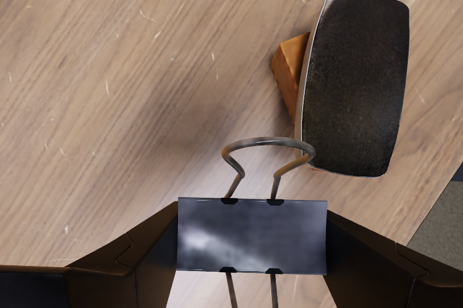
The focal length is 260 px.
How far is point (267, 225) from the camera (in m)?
0.090
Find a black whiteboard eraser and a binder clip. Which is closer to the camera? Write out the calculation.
Black whiteboard eraser: at (346, 109), depth ≈ 15.8 cm
Binder clip: at (205, 245), depth ≈ 9.0 cm
Depths: 9.0 < 15.8
Closer to the camera: binder clip
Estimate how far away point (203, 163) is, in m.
0.226
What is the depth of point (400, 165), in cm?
22.2
